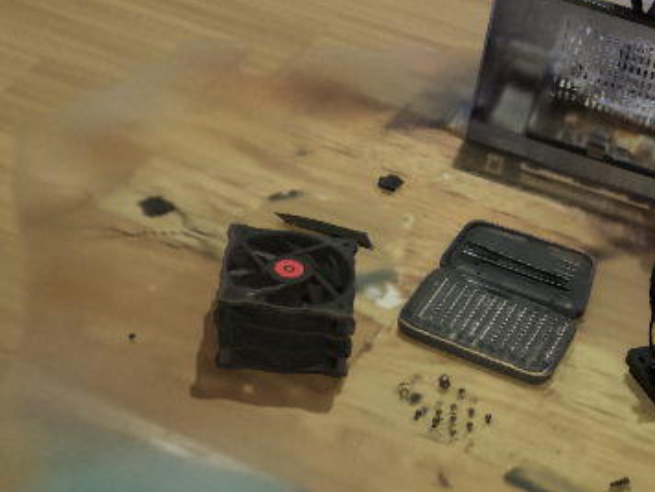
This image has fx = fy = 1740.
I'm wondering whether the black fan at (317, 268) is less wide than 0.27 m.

Yes.

